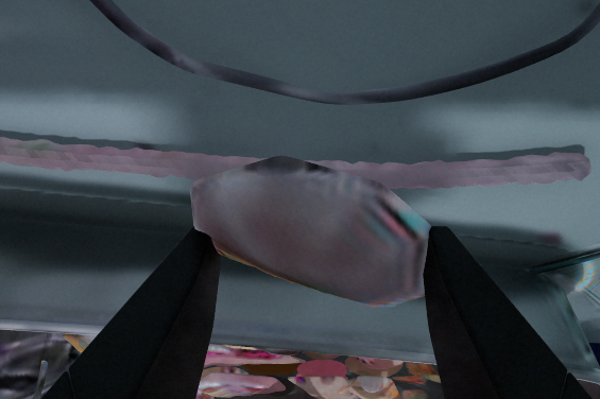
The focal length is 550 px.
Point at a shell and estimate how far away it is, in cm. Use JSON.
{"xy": [338, 250], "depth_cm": 9.6}
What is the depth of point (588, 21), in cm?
11.6
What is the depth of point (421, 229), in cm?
10.0
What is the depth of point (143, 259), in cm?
18.3
